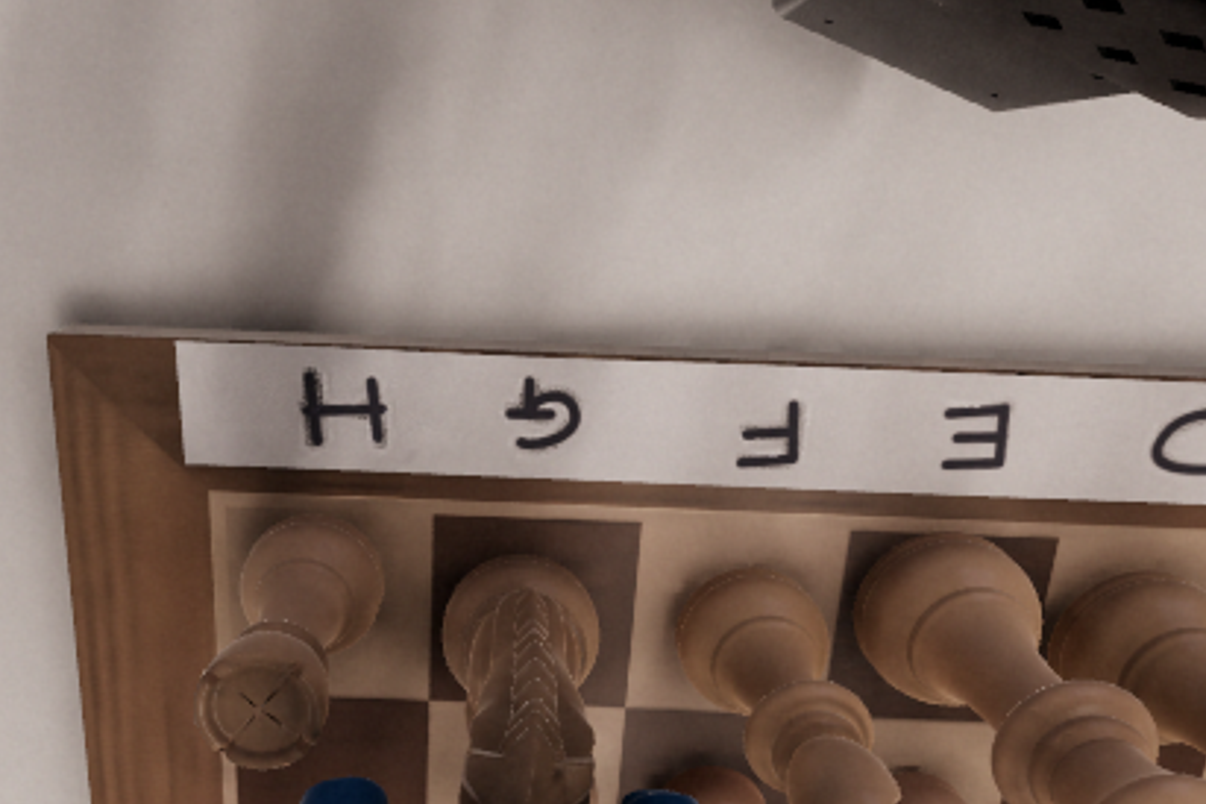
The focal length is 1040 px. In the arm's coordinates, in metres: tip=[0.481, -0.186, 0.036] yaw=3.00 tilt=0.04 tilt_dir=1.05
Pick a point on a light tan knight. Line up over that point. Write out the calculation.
Light tan knight: at (500, 632)
Where the gripper would land: (505, 768)
Gap right in the image ≈ -0.001 m
Gap up in the image ≈ 0.011 m
Image right, in the arm's axes = (cos(yaw), sin(yaw)) = (cos(3.00), sin(3.00)) = (-0.990, 0.141)
Image up, in the arm's axes = (-sin(yaw), cos(yaw)) = (-0.141, -0.990)
Move = gap right × image right + gap up × image up = -0.001 × (-0.990, 0.141) + 0.011 × (-0.141, -0.990) = (-0.001, -0.011) m
Target = tip + move = (0.481, -0.186) + (-0.001, -0.011) = (0.480, -0.197) m
Distance to move = √((-0.001)² + (-0.011)²) = 0.011 m
Lined up before the move (within 0.02 m)? 0.011 < 0.02, so yes
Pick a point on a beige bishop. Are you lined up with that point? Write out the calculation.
Beige bishop: at (764, 635)
Where the gripper would land: (505, 768)
Gap right in the image ≈ 0.046 m
Gap up in the image ≈ 0.006 m
Image right, in the arm's axes = (cos(yaw), sin(yaw)) = (cos(3.00), sin(3.00)) = (-0.990, 0.141)
Image up, in the arm's axes = (-sin(yaw), cos(yaw)) = (-0.141, -0.990)
Move = gap right × image right + gap up × image up = 0.046 × (-0.990, 0.141) + 0.006 × (-0.141, -0.990) = (-0.046, 0.001) m
Target = tip + move = (0.481, -0.186) + (-0.046, 0.001) = (0.435, -0.185) m
Distance to move = √((-0.046)² + 0.001²) = 0.046 m
Lined up (within 0.02 m)? 0.046 ≥ 0.02, so no
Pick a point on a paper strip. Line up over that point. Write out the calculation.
Paper strip: at (746, 441)
Where the gripper would land: (505, 768)
Gap right in the image ≈ 0.044 m
Gap up in the image ≈ 0.038 m
Image right, in the arm's axes = (cos(yaw), sin(yaw)) = (cos(3.00), sin(3.00)) = (-0.990, 0.141)
Image up, in the arm's axes = (-sin(yaw), cos(yaw)) = (-0.141, -0.990)
Move = gap right × image right + gap up × image up = 0.044 × (-0.990, 0.141) + 0.038 × (-0.141, -0.990) = (-0.049, -0.031) m
Target = tip + move = (0.481, -0.186) + (-0.049, -0.031) = (0.432, -0.217) m
Distance to move = √((-0.049)² + (-0.031)²) = 0.058 m
Lined up before the move (within 0.02 m)? 0.058 ≥ 0.02, so no
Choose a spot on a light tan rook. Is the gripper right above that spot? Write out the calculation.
Light tan rook: at (327, 603)
Where the gripper would land: (505, 768)
Gap right in the image ≈ -0.030 m
Gap up in the image ≈ 0.014 m
Image right, in the arm's axes = (cos(yaw), sin(yaw)) = (cos(3.00), sin(3.00)) = (-0.990, 0.141)
Image up, in the arm's axes = (-sin(yaw), cos(yaw)) = (-0.141, -0.990)
Move = gap right × image right + gap up × image up = -0.030 × (-0.990, 0.141) + 0.014 × (-0.141, -0.990) = (0.028, -0.018) m
Target = tip + move = (0.481, -0.186) + (0.028, -0.018) = (0.509, -0.204) m
Distance to move = √(0.028² + (-0.018)²) = 0.033 m
Lined up (within 0.02 m)? 0.033 ≥ 0.02, so no
